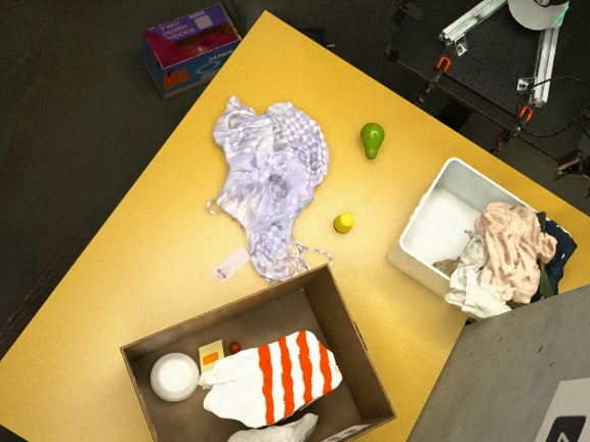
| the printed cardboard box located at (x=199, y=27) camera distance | 8 ft |
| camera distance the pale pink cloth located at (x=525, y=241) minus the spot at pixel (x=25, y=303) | -2 ft |
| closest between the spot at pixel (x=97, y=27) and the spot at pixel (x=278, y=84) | The spot at pixel (x=278, y=84) |
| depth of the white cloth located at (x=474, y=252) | 6 ft |
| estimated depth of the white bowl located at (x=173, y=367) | 5 ft |
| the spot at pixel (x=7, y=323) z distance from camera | 8 ft |
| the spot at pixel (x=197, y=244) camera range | 6 ft |
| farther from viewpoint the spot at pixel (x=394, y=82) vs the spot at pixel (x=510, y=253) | The spot at pixel (x=394, y=82) |
